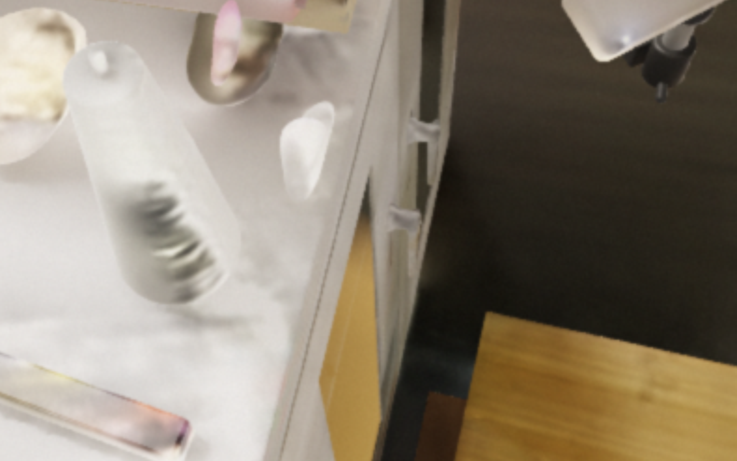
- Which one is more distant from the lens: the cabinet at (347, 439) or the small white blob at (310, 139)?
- The cabinet
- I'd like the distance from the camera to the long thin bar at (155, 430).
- 61.1 cm
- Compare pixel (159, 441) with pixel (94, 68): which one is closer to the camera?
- Pixel (94, 68)
